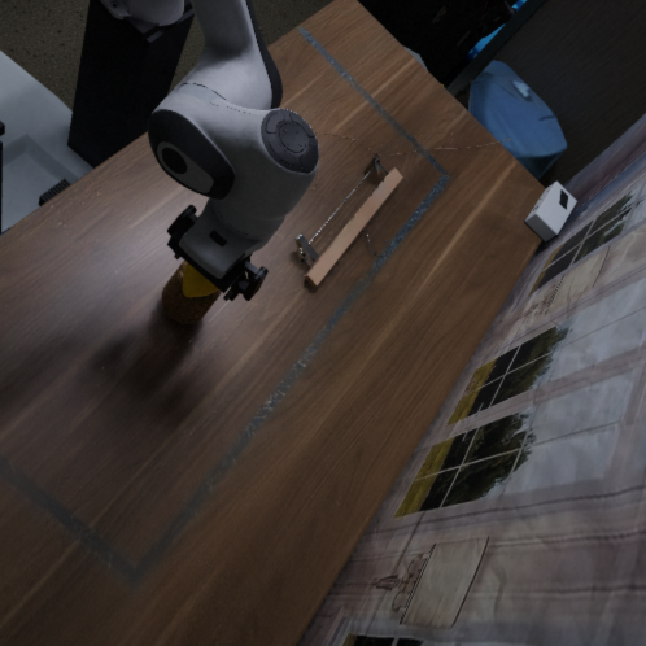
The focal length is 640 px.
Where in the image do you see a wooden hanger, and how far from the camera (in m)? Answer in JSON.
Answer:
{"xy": [354, 230], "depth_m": 1.215}

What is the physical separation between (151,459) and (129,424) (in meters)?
0.061

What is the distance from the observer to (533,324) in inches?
43.62

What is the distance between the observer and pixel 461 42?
1.094 meters

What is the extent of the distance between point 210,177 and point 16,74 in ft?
4.037

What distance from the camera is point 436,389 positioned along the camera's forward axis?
1.193m

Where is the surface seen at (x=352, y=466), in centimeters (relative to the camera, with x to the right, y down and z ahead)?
(4.9, 23.9, 106.0)

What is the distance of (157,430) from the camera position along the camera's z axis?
942 millimetres

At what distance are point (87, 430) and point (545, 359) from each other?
2.230ft

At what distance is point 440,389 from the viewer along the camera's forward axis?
1197 mm

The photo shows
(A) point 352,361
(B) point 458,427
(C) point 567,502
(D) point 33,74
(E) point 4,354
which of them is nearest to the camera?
(C) point 567,502

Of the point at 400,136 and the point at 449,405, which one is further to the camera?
the point at 400,136

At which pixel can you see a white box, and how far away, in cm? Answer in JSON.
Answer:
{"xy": [548, 223], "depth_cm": 144.5}

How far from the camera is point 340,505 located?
40.39 inches

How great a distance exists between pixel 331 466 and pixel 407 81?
925 mm

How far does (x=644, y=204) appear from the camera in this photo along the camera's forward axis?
1.077m

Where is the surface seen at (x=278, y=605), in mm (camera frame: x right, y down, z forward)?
(-66, 413, 927)

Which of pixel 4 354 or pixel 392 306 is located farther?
pixel 392 306

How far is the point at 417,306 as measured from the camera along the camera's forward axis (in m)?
1.245
